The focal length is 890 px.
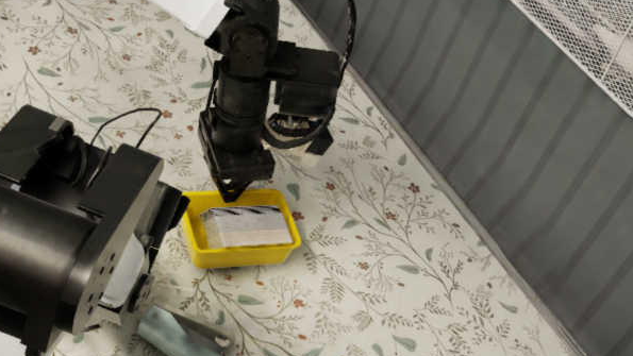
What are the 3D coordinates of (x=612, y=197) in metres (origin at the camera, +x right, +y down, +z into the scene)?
(0.353, 0.023, 1.061)

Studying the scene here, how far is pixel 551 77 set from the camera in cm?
111.1

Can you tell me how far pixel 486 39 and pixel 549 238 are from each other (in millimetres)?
278

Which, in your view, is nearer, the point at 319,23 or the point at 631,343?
the point at 631,343

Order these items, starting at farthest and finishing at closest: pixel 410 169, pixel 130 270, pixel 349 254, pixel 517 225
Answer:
pixel 410 169, pixel 517 225, pixel 349 254, pixel 130 270

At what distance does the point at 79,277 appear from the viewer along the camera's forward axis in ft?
1.535

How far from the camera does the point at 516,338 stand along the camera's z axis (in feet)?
3.573

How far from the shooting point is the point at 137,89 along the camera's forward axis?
1234 mm

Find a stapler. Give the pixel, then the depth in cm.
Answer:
(176, 342), 91.8 cm

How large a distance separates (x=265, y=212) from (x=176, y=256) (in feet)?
0.385

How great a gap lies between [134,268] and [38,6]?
74.0 centimetres

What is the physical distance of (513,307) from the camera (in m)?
1.126

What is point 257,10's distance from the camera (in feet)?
2.875

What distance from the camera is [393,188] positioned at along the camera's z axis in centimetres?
123.1

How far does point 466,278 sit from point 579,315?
5.78 inches

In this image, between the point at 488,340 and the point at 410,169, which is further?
the point at 410,169

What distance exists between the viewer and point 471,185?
125.4 cm

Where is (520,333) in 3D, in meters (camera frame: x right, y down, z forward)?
(0.252, 0.192, 1.097)

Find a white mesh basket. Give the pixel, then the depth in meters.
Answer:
(611,95), 0.874 meters
